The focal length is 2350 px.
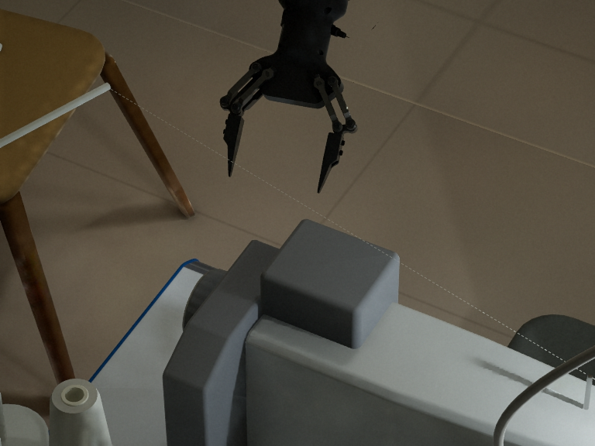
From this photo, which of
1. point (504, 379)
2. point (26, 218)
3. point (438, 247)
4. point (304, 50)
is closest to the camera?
point (504, 379)

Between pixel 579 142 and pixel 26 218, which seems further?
pixel 579 142

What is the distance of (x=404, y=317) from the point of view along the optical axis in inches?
84.35

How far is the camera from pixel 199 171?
3710mm

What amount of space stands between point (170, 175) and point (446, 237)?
437 millimetres

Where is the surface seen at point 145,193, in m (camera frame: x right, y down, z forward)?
(-0.239, -0.047, 3.676)

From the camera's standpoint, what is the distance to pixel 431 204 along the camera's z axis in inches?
143.87

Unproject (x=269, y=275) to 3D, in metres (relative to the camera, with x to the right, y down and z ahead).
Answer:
(-0.025, 0.047, 2.113)

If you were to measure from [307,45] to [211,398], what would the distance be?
1.283 ft

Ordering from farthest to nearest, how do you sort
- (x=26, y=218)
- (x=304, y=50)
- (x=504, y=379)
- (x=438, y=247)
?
(x=438, y=247)
(x=26, y=218)
(x=304, y=50)
(x=504, y=379)

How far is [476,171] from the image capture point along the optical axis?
12.161 feet

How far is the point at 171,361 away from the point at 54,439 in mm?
132

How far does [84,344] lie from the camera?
345.1 centimetres

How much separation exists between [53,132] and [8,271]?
1.485 ft

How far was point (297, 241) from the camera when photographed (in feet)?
7.025

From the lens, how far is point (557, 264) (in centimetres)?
356.2

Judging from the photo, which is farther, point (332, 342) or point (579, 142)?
point (579, 142)

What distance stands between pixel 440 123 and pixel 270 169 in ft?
0.962

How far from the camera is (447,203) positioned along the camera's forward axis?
3657 mm

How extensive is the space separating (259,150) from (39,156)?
66.7cm

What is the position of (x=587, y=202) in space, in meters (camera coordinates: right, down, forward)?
(0.452, -0.032, 3.656)

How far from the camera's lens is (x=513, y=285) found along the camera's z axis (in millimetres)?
3532

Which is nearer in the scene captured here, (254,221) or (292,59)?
(292,59)
